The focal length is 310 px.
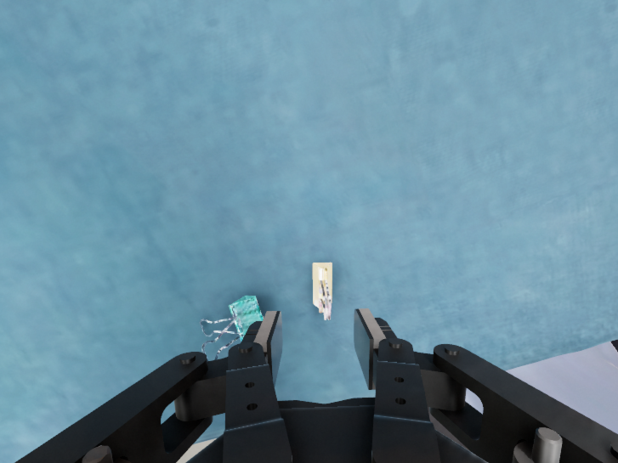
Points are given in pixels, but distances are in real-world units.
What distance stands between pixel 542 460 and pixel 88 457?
0.099 meters

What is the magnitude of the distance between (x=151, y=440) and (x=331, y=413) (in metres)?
0.049

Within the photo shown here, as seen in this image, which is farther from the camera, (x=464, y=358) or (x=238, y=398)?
(x=464, y=358)

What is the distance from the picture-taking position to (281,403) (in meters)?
0.080

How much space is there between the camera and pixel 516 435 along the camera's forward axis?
7.2cm

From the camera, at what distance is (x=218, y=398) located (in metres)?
0.100

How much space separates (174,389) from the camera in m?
0.087

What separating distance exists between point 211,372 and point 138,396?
0.024 m

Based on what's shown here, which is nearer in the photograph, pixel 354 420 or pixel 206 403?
pixel 354 420

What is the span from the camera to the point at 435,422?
0.340 meters

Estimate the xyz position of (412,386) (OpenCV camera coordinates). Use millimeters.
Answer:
(27, 40, 74)

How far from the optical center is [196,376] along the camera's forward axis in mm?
96

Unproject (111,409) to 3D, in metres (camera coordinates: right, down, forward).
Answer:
(-0.051, 0.046, 0.077)

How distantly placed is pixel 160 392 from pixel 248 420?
3.4 cm

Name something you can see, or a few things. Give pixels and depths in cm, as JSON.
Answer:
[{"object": "yellow binder clip", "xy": [322, 287], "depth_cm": 20.1}, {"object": "teal binder clip", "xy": [244, 314], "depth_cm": 22.0}]

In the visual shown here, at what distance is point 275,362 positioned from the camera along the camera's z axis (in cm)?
12.6

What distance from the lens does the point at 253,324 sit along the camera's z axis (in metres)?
0.141

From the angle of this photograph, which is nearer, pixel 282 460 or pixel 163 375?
pixel 282 460
